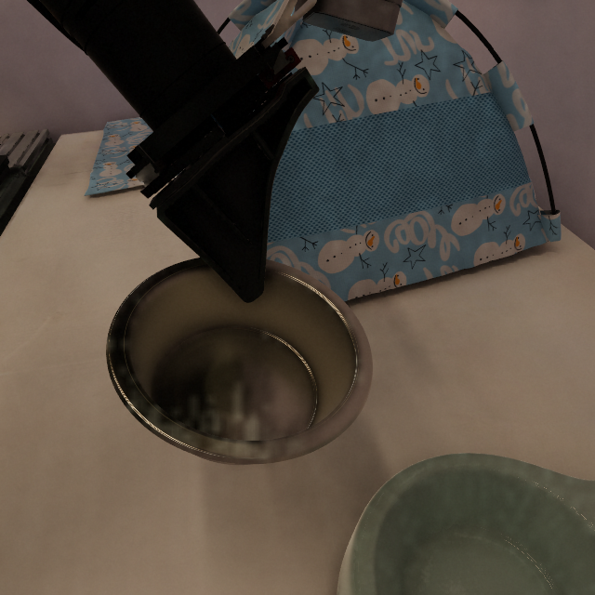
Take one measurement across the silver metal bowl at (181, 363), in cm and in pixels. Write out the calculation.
Actual span: about 12.9 cm
Edge pixels: (106, 358), (372, 365)
Span in pixels = sqrt((372 - 106)^2 + (365 - 358)^2) = 266 px
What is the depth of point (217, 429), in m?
0.248
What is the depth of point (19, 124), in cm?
99.0
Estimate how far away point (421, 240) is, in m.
0.480
